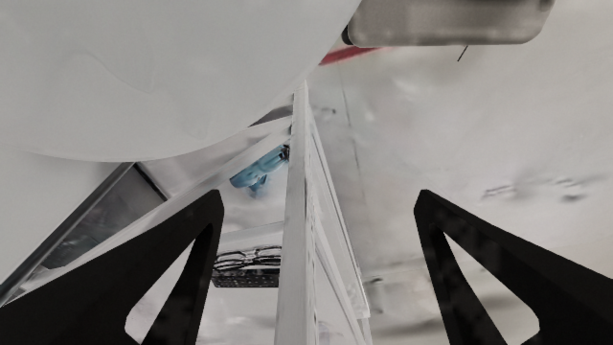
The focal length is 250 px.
Which of the black framed eyeglasses at [274, 259] and point [172, 168] is the camera farther from? Answer in a sentence.

Of the black framed eyeglasses at [274, 259] and point [172, 168], the one farther from the camera is point [172, 168].

Which of point [143, 287] and point [181, 184] is the camera farther from? Answer in a sentence.

Of point [143, 287] and point [181, 184], the one farther from the camera is point [181, 184].

Which of point [230, 323] and point [193, 317] is the camera farther from? Answer in a sentence.

Of point [230, 323] and point [193, 317], the one farther from the camera is point [230, 323].

Which of point [460, 328] and point [382, 13] is the camera farther from? Answer in a sentence.

Of point [460, 328] and point [382, 13], the one farther from the camera is point [382, 13].

What distance separates point [181, 184] from the black framed eyeglasses at [274, 259]? Answer in a sentence.

Point [181, 184] and the black framed eyeglasses at [274, 259] sit about 0.621 metres from each other.

If you stretched a string from point [193, 317] straight to point [172, 168], how long would it be? Answer in a sentence.

The actual distance between point [193, 317] and point [172, 168] is close to 0.861 metres.

dist point [460, 328] to point [143, 287]? Answer in a sentence.

Measured point to point, point [460, 328] and point [143, 287] are 0.099 metres apart.

